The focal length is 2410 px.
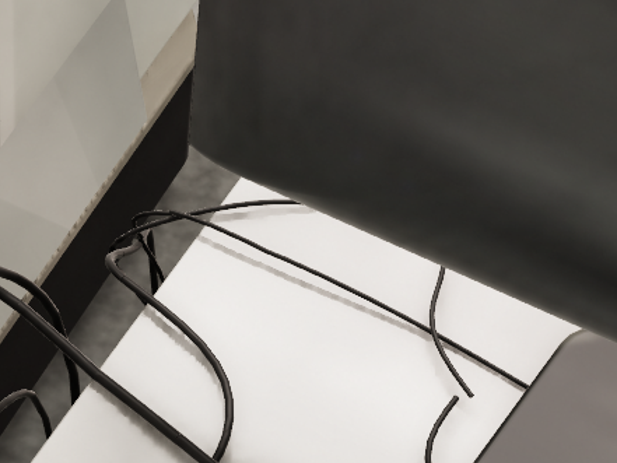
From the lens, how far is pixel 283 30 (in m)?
0.897

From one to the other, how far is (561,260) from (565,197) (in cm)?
3.5

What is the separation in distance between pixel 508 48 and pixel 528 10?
0.070 feet

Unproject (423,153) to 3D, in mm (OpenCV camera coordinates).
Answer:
(43, -29, 897)

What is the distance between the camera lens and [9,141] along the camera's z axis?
5.487 ft

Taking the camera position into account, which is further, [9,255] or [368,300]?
[9,255]

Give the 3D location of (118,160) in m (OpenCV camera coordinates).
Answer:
(-0.145, -0.054, 1.841)

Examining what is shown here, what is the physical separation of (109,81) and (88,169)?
6.7 cm

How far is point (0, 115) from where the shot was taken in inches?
64.52

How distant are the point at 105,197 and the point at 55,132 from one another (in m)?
0.145

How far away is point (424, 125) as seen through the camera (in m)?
0.886

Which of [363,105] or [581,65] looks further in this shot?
[363,105]

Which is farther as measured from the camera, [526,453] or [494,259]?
[526,453]

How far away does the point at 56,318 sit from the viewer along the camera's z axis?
126.2cm

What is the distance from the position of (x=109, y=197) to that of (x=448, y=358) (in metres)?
0.841

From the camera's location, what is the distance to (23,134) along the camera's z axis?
5.541 feet

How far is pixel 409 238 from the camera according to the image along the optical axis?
0.942 meters

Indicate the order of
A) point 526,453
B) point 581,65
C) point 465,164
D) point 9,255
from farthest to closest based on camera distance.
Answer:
point 9,255 > point 526,453 > point 465,164 > point 581,65

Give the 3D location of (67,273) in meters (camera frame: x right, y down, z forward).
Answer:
(-0.185, 0.032, 1.853)

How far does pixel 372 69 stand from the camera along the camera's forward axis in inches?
34.64

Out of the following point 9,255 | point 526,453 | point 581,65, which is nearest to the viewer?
point 581,65

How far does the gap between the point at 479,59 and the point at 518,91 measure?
0.71 inches

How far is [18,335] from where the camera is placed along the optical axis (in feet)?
5.901
